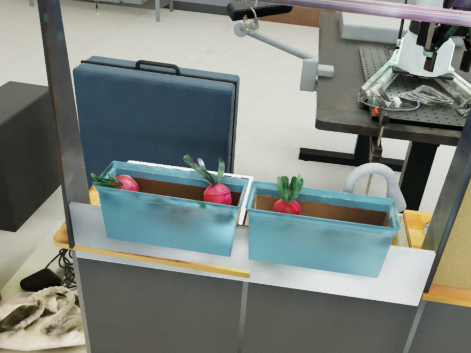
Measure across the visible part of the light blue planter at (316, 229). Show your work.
True size ≈ 24.3 cm
Edge pixels: (248, 220), (392, 239)
Apparent size = sqrt((392 - 248)^2 + (239 - 220)^2) = 145 px
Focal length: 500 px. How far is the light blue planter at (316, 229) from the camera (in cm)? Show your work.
Depth = focal length * true size / apparent size = 500 * 24.3 / 145 = 83.8 cm
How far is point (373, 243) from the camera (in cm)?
85.2
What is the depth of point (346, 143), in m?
2.72
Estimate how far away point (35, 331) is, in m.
1.46
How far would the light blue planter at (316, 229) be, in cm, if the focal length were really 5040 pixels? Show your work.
Depth = focal length * true size / apparent size = 5040 * 24.3 / 145 = 844.6 cm
